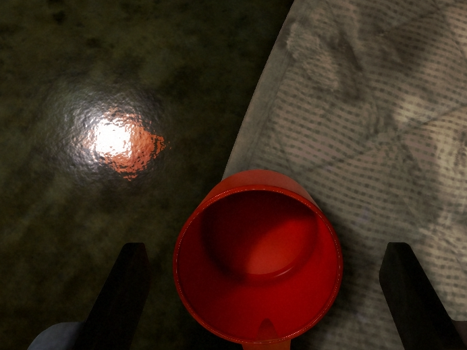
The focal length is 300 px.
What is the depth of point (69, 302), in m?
0.139
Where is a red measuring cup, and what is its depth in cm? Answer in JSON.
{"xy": [268, 294], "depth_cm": 12.1}
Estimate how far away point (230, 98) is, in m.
0.155
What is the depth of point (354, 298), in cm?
13.0
